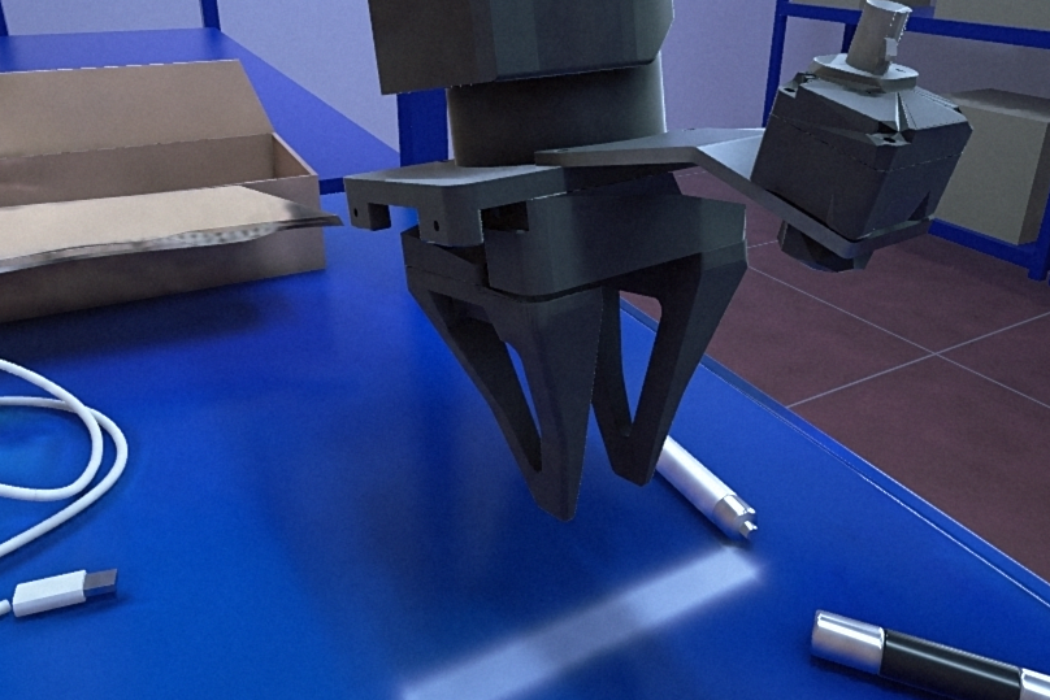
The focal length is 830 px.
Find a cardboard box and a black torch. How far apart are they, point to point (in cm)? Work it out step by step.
Cardboard box: at (166, 207), depth ≈ 42.5 cm
Black torch: at (1048, 691), depth ≈ 21.1 cm
Gap in the image plane ≈ 34.9 cm
Depth gap = 42.5 - 21.1 = 21.4 cm
Total distance = sqrt(gap in the image plane^2 + depth gap^2) = sqrt(34.9^2 + 21.4^2) = 40.9 cm
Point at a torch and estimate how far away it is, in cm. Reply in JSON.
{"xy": [686, 478], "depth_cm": 29.5}
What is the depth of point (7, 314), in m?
0.43
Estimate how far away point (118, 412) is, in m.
0.35
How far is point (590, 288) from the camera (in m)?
0.19
